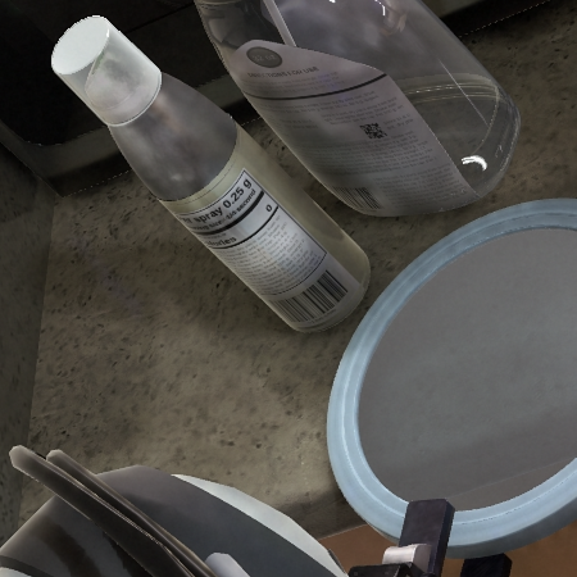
**Question:** Planning a pinch grasp: is the slim bottle at (301, 250) narrower than the 0.3 feet finger gap?
**Answer:** Yes.

**Question:** Please tell me the depth of the bottle cap at (101, 64) as seen from the camera. [feet] A rough figure will do. Just the number.
**Answer:** 4

**Question:** The bottle cap at (101, 64) less wide than 0.05 feet?
**Answer:** No.

